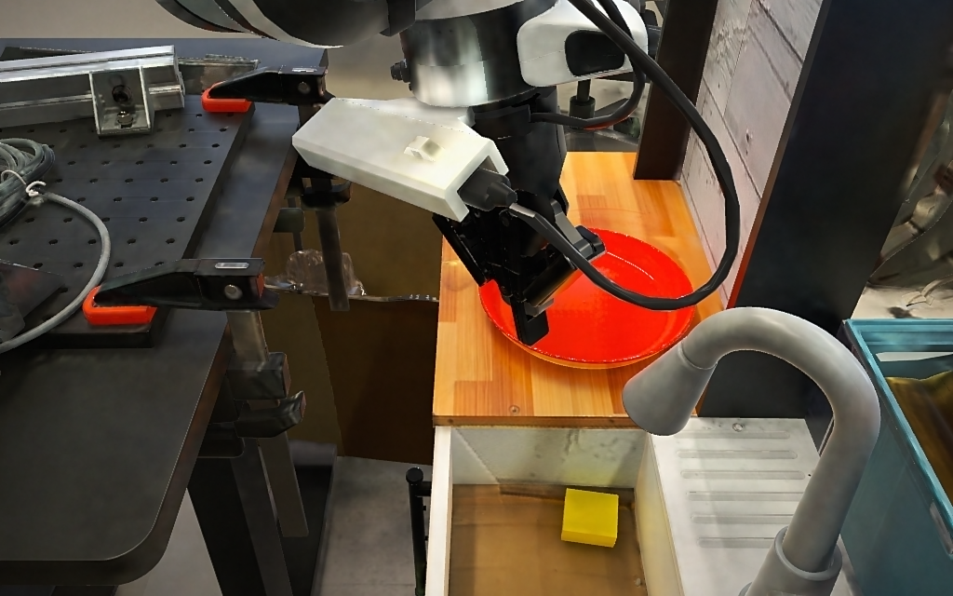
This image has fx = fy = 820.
### What's the z-distance of the yellow block from the camera?
a) 237.8 centimetres b) 121.2 centimetres c) 61.8 centimetres d) 466.5 centimetres
c)

### What's the actual width across the yellow block?
a) 0.5 centimetres b) 4.1 centimetres c) 2.0 centimetres d) 1.0 centimetres
b)

